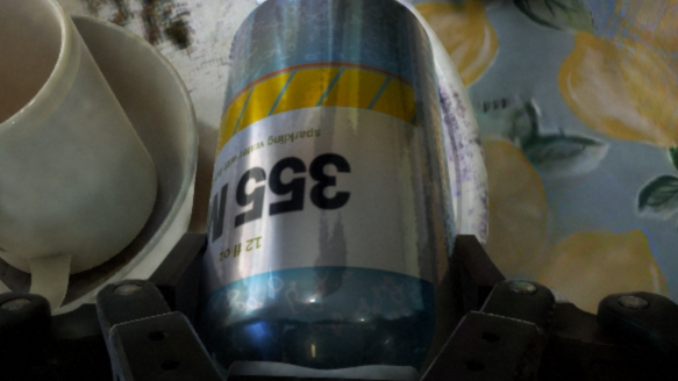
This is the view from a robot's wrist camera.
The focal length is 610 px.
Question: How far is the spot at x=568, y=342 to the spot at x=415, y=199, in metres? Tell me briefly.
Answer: distance from the spot at x=568, y=342 to the spot at x=415, y=199 is roughly 0.045 metres

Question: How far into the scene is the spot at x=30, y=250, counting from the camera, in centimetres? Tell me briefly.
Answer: The spot at x=30, y=250 lies at roughly 25.1 centimetres from the camera.

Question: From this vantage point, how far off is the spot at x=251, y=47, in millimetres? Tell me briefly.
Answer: From where the picture was taken, the spot at x=251, y=47 is about 170 millimetres away.

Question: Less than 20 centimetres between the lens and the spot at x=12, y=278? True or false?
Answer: false

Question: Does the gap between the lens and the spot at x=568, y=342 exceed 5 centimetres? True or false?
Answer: true

